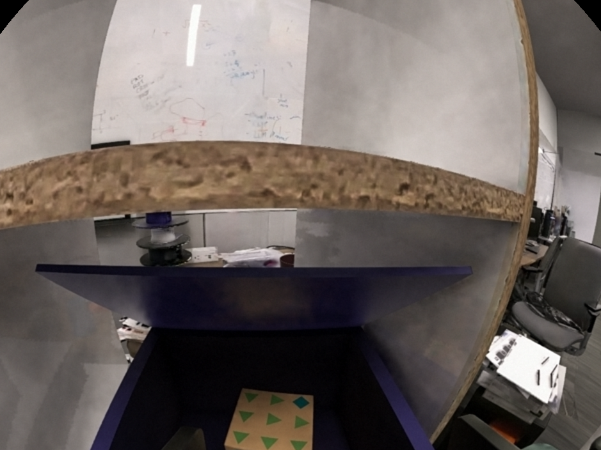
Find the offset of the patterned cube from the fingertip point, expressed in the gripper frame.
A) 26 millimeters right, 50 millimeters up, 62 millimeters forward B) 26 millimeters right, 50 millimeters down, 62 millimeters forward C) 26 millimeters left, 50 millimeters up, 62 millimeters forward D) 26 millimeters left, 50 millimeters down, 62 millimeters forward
D
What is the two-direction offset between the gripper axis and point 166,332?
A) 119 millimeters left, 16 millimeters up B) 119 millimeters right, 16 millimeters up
A
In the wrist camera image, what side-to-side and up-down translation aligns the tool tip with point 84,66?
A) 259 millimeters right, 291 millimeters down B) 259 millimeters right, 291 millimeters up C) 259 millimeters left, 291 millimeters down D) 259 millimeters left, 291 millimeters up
D
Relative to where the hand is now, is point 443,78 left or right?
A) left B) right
B
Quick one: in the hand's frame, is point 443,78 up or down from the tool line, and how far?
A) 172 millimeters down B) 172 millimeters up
B
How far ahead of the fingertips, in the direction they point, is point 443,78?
14 millimeters
